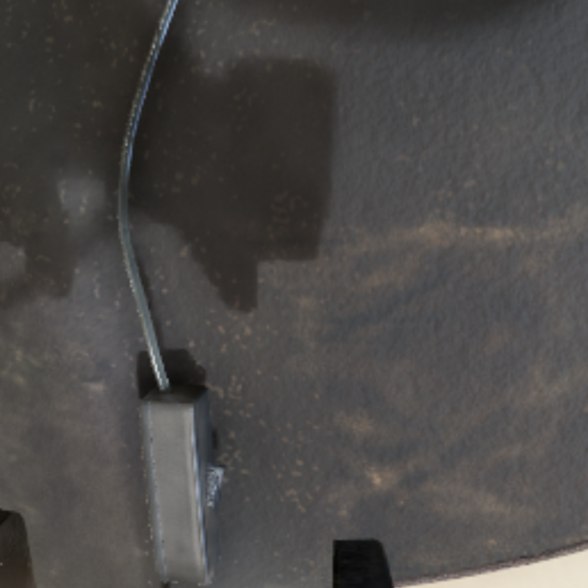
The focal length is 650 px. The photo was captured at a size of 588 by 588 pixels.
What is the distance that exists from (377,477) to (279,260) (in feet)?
0.216

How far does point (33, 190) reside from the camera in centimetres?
17.8

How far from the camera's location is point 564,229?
142mm

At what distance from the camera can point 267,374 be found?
0.179 metres

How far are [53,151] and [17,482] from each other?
10.9 centimetres

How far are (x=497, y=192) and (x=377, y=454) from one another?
0.077m

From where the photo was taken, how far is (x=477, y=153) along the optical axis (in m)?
0.145

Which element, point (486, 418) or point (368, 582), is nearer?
point (368, 582)

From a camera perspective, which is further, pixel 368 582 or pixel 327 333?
pixel 327 333

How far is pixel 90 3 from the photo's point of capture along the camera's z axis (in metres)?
0.172

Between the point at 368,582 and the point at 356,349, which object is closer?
the point at 368,582

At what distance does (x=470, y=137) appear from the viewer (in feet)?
0.476

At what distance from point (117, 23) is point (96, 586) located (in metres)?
0.178

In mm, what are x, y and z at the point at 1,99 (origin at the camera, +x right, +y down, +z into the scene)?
(-89, -54, 175)

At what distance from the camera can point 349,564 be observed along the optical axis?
0.254 ft

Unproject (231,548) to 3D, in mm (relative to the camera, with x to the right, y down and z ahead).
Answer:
(-19, 79, 191)

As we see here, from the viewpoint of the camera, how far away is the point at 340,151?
6.21 inches
